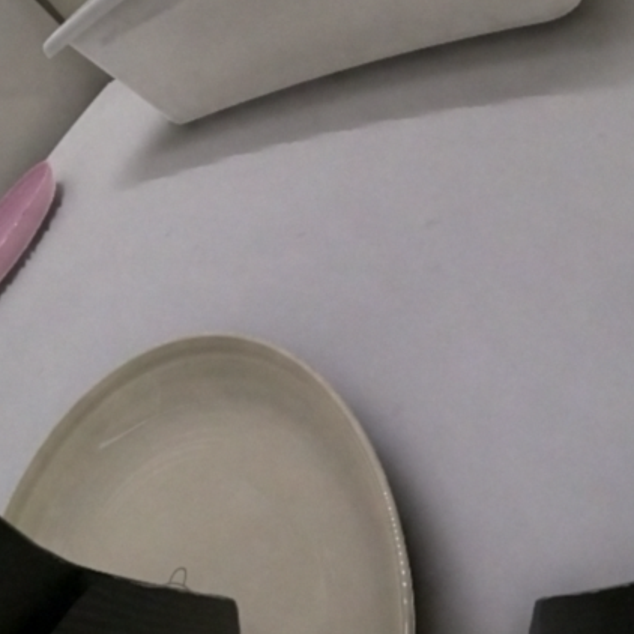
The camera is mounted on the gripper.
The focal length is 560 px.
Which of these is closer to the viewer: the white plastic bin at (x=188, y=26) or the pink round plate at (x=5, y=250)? The white plastic bin.
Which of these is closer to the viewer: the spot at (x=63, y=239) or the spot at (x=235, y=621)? The spot at (x=235, y=621).
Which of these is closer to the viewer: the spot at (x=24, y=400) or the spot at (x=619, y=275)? The spot at (x=619, y=275).
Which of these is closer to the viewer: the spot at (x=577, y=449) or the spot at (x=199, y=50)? The spot at (x=577, y=449).
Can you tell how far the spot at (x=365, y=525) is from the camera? Around 14.0 centimeters.
